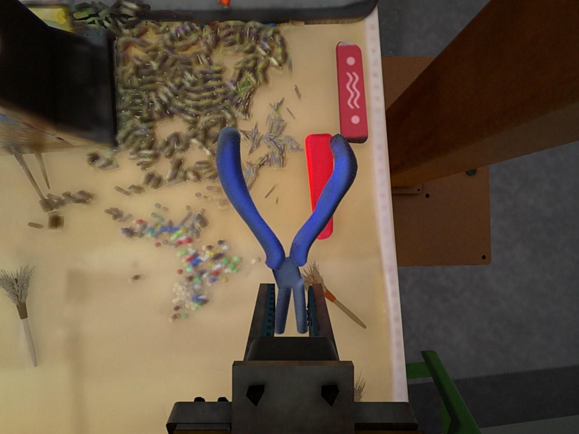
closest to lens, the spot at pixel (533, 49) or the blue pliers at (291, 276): blue pliers at (291, 276)
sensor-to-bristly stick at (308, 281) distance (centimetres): 18.9
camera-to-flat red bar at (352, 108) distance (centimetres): 19.3
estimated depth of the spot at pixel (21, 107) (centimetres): 14.8
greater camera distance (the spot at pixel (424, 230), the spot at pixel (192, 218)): spot at pixel (424, 230)
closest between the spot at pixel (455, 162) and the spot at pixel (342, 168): spot at pixel (342, 168)
